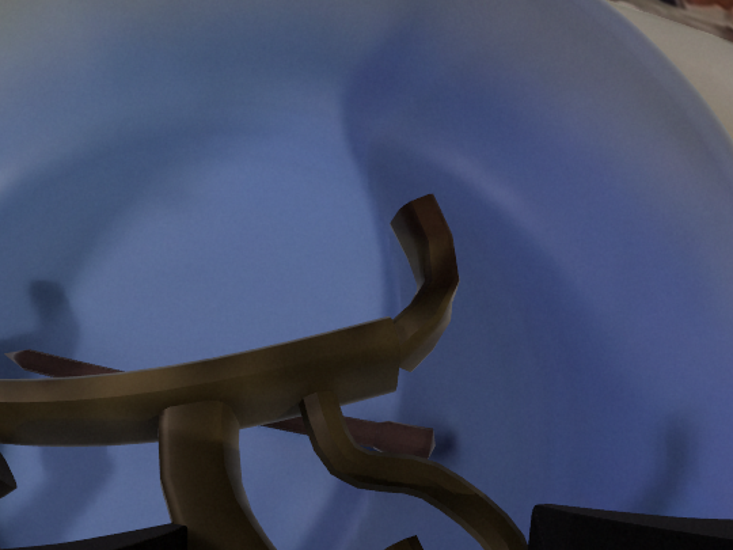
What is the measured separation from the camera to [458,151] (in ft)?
0.747

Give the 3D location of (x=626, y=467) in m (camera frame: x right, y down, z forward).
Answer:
(0.069, 0.050, 0.163)

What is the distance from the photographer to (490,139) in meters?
0.217

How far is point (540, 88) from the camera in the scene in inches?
7.75

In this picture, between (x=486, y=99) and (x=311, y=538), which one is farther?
(x=486, y=99)

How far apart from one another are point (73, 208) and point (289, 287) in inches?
3.67

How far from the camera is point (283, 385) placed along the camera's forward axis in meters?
0.093

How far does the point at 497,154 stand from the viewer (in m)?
0.217

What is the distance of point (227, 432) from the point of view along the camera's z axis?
0.092m

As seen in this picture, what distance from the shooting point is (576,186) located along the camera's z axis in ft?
0.641

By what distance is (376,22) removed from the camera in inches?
8.67

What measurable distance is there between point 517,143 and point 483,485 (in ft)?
0.351

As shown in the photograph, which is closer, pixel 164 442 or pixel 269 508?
pixel 164 442

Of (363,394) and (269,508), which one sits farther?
(269,508)

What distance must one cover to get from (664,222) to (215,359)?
0.425ft

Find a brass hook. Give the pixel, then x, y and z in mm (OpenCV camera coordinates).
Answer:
(230, 538), at (-18, 34, 81)

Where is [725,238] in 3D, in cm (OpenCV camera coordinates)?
(8.9, -1.0, 15.0)

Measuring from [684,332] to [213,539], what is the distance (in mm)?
129
